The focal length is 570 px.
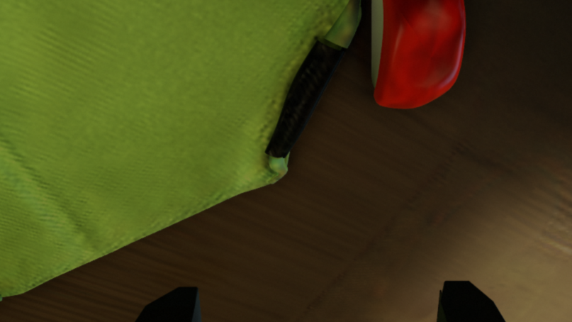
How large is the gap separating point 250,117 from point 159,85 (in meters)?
0.04

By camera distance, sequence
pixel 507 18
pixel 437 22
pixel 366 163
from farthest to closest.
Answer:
pixel 366 163
pixel 507 18
pixel 437 22

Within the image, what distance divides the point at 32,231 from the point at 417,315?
0.19m

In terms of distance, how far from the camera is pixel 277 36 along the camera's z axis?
0.685 feet

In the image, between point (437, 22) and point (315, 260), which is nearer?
point (437, 22)

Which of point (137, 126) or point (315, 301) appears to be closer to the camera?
point (137, 126)

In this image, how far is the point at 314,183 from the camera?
0.25m

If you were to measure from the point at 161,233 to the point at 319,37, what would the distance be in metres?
0.11

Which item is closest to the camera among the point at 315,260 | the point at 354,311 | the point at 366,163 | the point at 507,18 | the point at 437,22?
the point at 437,22

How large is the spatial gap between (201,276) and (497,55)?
16.4cm

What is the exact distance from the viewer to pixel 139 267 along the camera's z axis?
0.864ft

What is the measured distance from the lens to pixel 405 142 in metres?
0.24

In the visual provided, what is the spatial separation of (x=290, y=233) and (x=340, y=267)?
34mm

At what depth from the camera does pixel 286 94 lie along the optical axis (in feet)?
0.72

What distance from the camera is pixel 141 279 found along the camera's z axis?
26.7 centimetres

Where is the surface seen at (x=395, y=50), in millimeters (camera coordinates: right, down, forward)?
(36, -37, 187)

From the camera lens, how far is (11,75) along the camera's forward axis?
0.680 ft

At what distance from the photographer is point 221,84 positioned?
21.7cm

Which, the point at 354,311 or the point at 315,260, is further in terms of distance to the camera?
the point at 354,311

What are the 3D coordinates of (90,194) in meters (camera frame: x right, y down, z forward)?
(-0.079, 0.014, 0.238)

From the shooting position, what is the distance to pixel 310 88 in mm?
210

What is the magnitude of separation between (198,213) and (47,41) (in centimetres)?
9.2

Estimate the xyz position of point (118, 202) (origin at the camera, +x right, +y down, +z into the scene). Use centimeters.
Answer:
(-6.9, 1.7, 24.1)
